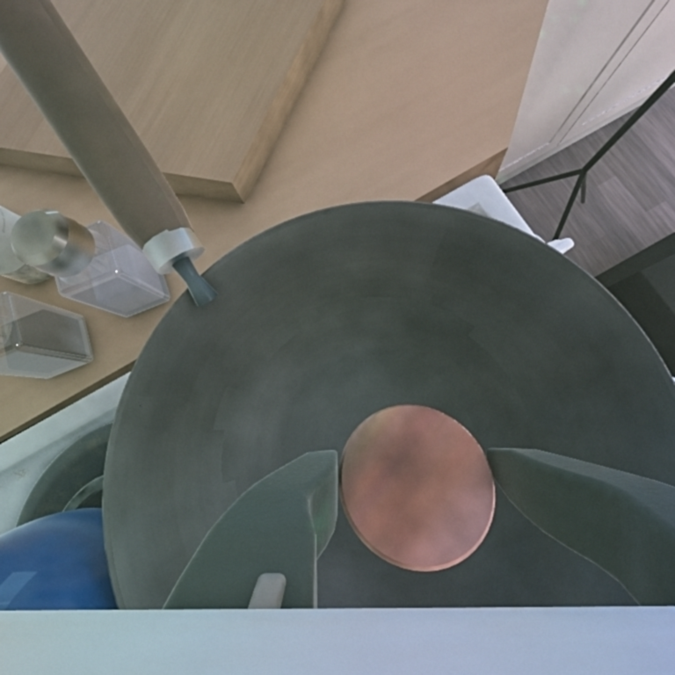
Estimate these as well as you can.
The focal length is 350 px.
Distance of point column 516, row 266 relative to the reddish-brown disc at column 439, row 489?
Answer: 12.1 cm
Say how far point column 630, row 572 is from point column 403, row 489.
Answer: 7.0 cm
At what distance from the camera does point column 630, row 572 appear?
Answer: 8.0 cm
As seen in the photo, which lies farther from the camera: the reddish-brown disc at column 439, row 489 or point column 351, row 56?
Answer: Point column 351, row 56
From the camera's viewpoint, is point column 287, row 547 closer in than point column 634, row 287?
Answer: Yes
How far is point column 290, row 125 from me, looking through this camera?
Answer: 30.7 cm
